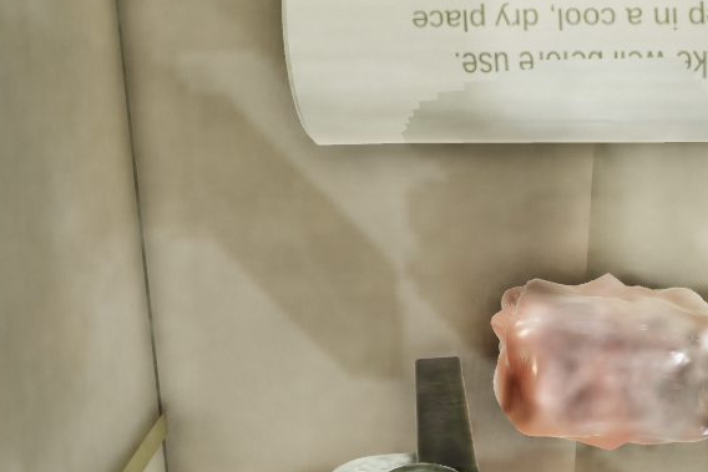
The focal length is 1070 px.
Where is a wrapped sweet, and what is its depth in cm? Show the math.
Location: (606, 376)
Opposite edges: (609, 273), (616, 446)
Apparent size = √((616 − 609)² + (446 − 273)²) = 173 px
Physical size ≈ 2.6 cm
Depth = focal length × physical size / apparent size = 1070 × 2.6 / 173 = 16.1 cm
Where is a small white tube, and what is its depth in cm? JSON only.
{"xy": [683, 66], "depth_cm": 13.3}
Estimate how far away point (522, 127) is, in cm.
14.2
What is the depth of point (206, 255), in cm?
17.5
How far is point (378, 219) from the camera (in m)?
0.172
